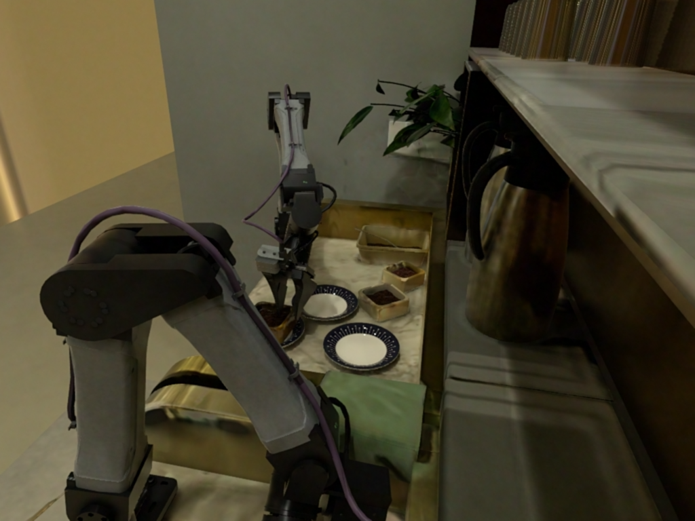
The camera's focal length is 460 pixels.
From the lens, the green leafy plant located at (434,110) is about 34.2 inches away.
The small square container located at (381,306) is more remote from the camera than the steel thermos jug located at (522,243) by 15.4 inches.
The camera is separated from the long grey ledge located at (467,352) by 25.7 inches.
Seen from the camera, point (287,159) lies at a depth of 36.9 inches.
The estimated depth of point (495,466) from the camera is 19.0 inches.
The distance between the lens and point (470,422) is 21.1 inches.
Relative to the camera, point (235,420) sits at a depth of 24.1 inches.
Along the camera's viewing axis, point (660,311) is 20.3 inches out.
